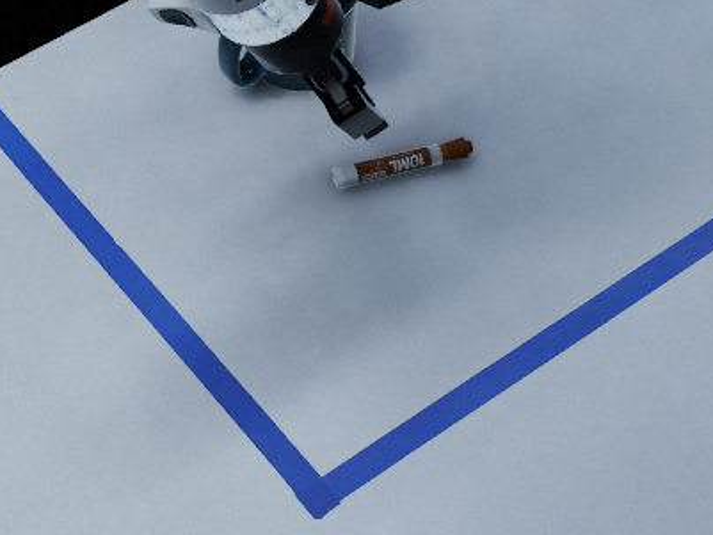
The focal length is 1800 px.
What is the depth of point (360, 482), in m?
1.313
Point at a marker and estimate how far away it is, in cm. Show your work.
Pixel: (383, 164)
Edges: (332, 179), (441, 152)
Size in pixels = sqrt((441 - 332)^2 + (179 - 152)^2) = 112 px
Actual size ≈ 9.3 cm
Depth = focal length * actual size / size in pixels = 1800 * 9.3 / 112 = 149.5 cm
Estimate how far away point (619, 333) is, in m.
1.391
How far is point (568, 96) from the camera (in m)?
1.553
